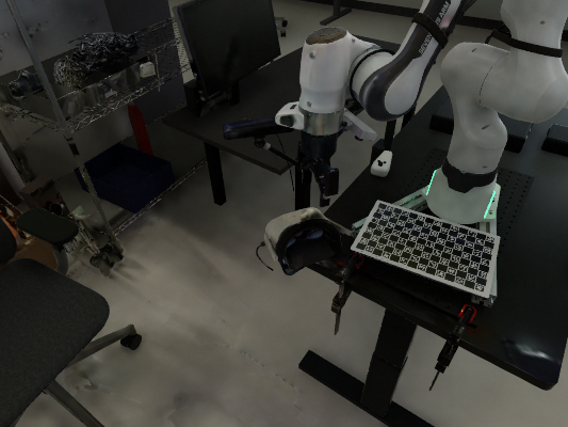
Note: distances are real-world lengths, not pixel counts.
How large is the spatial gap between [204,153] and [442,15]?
75.56 inches

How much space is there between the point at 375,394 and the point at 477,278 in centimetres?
63.0

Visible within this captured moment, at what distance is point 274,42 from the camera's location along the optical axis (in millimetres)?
1856

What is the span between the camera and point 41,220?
1.289m

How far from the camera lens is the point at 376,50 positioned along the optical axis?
0.691 m

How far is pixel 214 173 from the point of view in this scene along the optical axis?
6.973 ft

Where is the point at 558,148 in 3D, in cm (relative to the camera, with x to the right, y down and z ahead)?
(87.5, -20.6, 128.4)

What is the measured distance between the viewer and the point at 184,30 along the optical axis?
1409mm

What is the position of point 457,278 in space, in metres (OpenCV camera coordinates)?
(0.373, 0.138, 0.860)

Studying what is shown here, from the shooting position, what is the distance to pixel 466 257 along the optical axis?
0.903m

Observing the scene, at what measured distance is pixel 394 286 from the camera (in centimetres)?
90.3

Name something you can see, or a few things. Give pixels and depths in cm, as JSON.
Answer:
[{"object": "office chair", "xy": [54, 320], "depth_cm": 121.9}, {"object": "small black box", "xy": [558, 143], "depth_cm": 127.5}, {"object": "vr headset", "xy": [307, 240], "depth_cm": 102.0}, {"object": "white handheld controller", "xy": [379, 163], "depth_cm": 120.5}]

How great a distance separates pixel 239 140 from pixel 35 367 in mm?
1042

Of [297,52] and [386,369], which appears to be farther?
[297,52]

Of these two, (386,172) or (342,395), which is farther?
(342,395)

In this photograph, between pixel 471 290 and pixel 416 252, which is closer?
pixel 471 290

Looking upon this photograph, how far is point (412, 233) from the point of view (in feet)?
3.161

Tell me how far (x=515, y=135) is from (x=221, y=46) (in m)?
1.109
